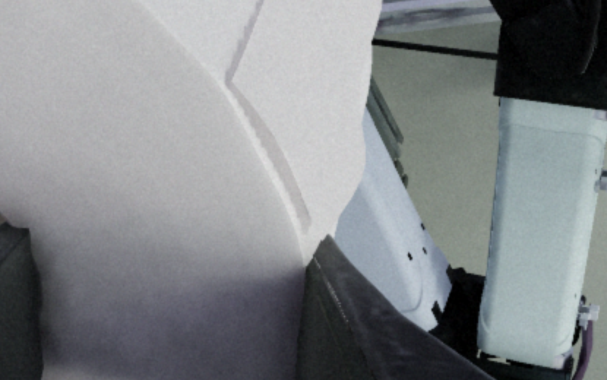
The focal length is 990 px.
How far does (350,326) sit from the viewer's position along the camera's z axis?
0.334 feet

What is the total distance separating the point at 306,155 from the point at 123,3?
0.032m

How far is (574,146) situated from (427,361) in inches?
17.82

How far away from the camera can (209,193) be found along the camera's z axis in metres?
0.121

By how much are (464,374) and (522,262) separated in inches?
19.77

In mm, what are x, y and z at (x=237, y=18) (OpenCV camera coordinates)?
(-9, -22, 129)

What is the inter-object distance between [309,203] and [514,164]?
1.440ft

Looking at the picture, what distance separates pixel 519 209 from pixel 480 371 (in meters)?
0.481

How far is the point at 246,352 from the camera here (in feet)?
0.437

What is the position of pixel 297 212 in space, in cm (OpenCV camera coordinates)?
(-0.1, 0.3, 12.4)

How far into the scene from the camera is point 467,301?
66.1 cm

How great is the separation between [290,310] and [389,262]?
19.10 inches

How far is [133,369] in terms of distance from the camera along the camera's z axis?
0.138m

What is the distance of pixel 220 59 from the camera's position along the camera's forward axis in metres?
0.118

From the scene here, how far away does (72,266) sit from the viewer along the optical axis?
0.424 feet

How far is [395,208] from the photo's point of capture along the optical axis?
605mm

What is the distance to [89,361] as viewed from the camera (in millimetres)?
138

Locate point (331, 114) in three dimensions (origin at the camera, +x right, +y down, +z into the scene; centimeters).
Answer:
(0.4, -1.1, 14.3)
